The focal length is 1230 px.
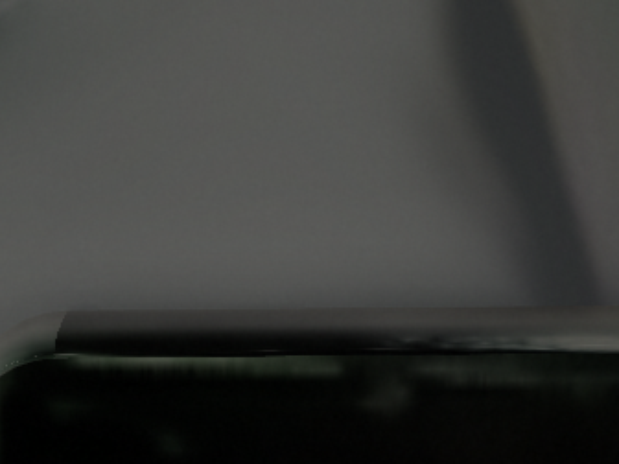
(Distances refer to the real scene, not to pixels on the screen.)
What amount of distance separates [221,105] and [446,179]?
0.077 ft

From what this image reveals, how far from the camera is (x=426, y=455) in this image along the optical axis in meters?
0.12

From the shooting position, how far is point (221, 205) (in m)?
0.12

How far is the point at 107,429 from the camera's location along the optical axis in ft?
0.38

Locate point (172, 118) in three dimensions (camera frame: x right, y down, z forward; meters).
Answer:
(-0.013, -0.011, 0.120)

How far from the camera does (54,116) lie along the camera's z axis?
0.12m

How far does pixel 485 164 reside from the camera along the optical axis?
0.12m

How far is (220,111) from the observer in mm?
120

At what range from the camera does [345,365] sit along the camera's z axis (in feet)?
0.38

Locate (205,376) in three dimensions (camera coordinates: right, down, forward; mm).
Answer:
(-10, 14, 114)

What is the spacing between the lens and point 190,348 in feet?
0.37

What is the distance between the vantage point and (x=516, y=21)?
4.70 inches

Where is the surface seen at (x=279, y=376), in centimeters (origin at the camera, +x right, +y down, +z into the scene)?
(-0.3, 1.4, 11.4)
